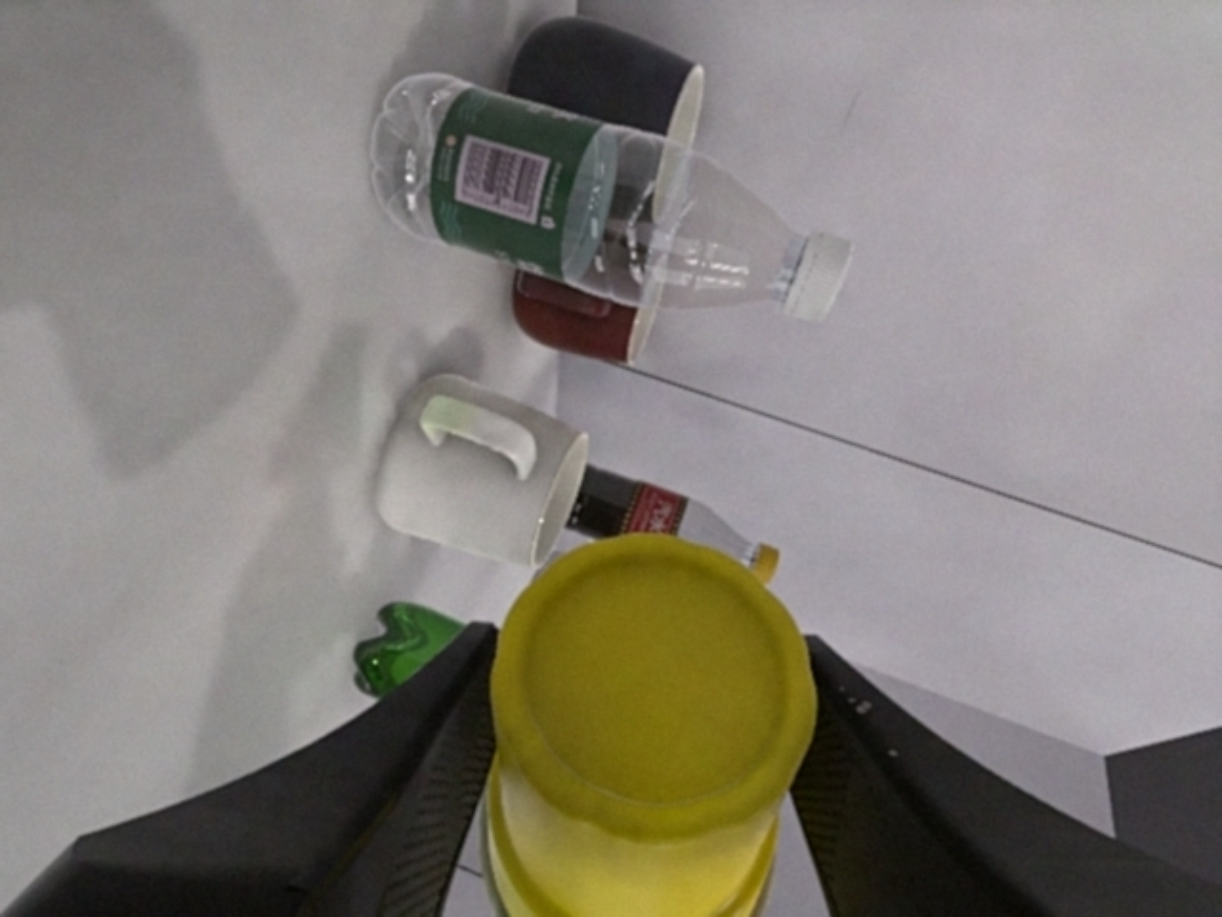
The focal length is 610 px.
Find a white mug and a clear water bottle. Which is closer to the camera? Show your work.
White mug: pixel (447, 491), depth ≈ 30.5 cm
Clear water bottle: pixel (623, 197), depth ≈ 20.6 cm
Compare the depths: 20.6 < 30.5
Closer: clear water bottle
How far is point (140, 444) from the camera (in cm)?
17.5
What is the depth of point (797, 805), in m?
0.102
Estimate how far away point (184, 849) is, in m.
0.051
